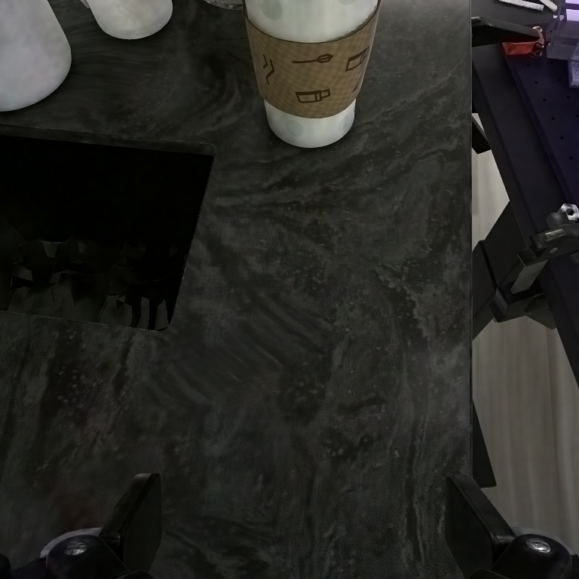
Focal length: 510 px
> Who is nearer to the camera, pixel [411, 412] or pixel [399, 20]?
pixel [411, 412]
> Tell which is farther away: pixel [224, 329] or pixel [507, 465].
pixel [507, 465]
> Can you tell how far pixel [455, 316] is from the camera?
0.305 m
